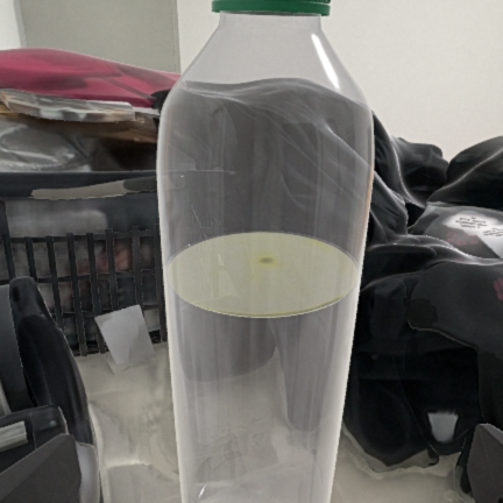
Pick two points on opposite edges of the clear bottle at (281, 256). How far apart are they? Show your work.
True size ≈ 7.9 cm
Edges: (162, 256), (362, 256)
Size in the image = 362 - 162 = 200 px
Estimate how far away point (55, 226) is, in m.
0.37
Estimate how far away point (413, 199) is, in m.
0.56
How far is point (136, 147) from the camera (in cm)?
38.0
